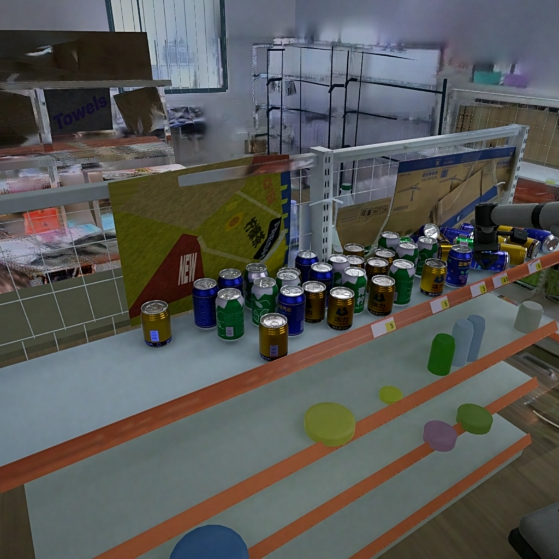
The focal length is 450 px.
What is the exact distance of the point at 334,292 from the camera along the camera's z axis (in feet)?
3.645

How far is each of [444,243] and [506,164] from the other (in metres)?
0.455

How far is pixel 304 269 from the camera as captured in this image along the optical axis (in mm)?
1233

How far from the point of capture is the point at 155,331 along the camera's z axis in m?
1.024

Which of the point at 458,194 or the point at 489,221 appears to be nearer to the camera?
the point at 489,221

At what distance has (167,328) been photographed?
1.041m

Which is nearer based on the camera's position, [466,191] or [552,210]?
[552,210]

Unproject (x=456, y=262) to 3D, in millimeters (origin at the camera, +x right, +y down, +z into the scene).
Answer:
(499, -47, 1282)

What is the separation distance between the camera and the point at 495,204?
1.183m

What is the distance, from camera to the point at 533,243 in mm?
1482

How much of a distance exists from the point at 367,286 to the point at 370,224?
23.8 centimetres

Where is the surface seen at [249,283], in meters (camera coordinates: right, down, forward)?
(-0.076, 0.010, 1.155)

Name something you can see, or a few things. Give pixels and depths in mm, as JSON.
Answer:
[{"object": "standing gold can", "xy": [268, 348], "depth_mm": 985}, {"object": "standing green can", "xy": [233, 310], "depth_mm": 1026}]

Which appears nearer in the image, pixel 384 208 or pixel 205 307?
pixel 205 307

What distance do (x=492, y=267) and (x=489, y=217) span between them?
272mm

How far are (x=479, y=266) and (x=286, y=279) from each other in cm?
67.4

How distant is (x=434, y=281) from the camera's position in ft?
4.103

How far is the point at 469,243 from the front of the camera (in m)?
1.479
